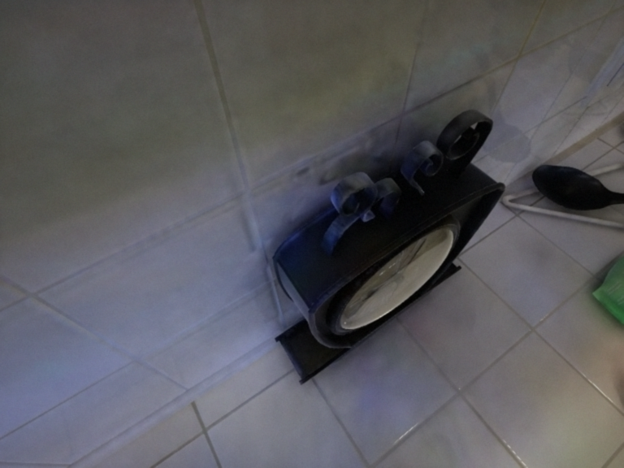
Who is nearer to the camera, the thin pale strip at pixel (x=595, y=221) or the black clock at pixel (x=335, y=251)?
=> The black clock
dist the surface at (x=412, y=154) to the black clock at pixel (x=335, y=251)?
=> Approx. 7.4 centimetres
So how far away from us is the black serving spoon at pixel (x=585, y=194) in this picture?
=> Approx. 46.6 centimetres
